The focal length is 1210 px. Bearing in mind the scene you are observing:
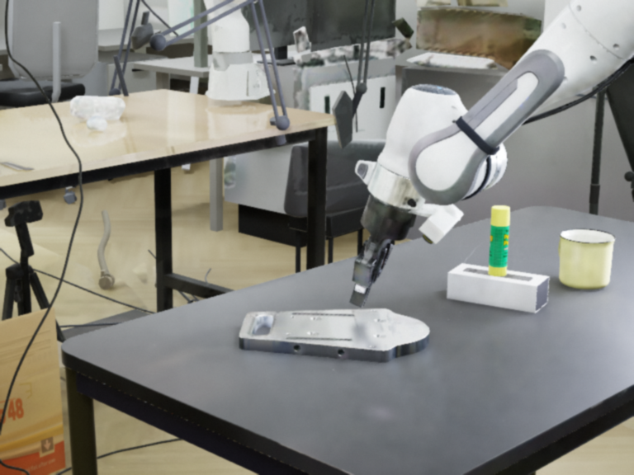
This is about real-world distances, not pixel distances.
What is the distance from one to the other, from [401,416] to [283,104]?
5.891 ft

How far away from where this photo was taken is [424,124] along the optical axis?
67.77 inches

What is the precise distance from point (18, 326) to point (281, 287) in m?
0.984

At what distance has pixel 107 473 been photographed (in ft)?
9.747

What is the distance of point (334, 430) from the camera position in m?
1.491

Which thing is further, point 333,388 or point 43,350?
point 43,350

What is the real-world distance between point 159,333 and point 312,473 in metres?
0.486

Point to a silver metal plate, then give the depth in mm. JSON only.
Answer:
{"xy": [338, 326], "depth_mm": 1808}

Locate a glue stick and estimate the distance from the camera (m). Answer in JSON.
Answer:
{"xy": [498, 246], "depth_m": 1.968}

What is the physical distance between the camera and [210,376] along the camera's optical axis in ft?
5.450

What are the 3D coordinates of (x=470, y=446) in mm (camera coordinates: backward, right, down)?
(-1452, 184, 252)

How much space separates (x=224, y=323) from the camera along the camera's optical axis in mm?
1875

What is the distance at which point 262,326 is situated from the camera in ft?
6.105

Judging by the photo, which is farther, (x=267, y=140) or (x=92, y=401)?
(x=267, y=140)

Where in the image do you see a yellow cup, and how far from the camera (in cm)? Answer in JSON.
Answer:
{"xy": [595, 256], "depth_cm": 204.8}

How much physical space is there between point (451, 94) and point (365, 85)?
1.786 metres

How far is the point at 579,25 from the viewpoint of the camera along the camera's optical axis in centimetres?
157.6

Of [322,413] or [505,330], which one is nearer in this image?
[322,413]

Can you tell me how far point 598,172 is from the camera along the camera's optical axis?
3397 millimetres

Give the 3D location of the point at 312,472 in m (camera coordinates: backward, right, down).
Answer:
(-1.422, -0.005, 0.277)
